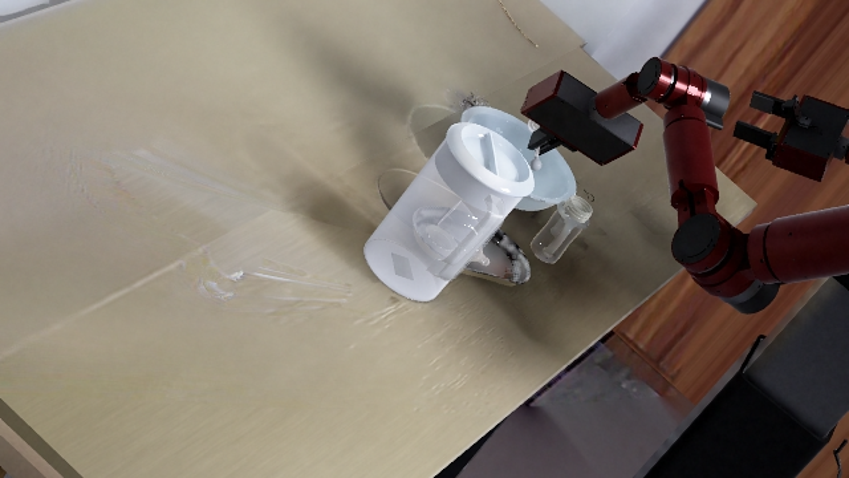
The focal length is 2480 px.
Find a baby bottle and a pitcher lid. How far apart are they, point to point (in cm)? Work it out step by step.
Baby bottle: pixel (573, 210), depth: about 351.9 cm
Pitcher lid: pixel (499, 161), depth: about 323.6 cm
Gap in the image plane: about 12.9 cm
Depth gap = 351.9 - 323.6 = 28.3 cm
Distance = sqrt(gap in the image plane^2 + depth gap^2) = sqrt(12.9^2 + 28.3^2) = 31.1 cm
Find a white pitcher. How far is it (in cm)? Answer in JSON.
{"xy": [410, 252], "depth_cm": 323.5}
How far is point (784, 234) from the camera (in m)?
3.14
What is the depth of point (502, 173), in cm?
321.6
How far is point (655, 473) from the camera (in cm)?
366.5
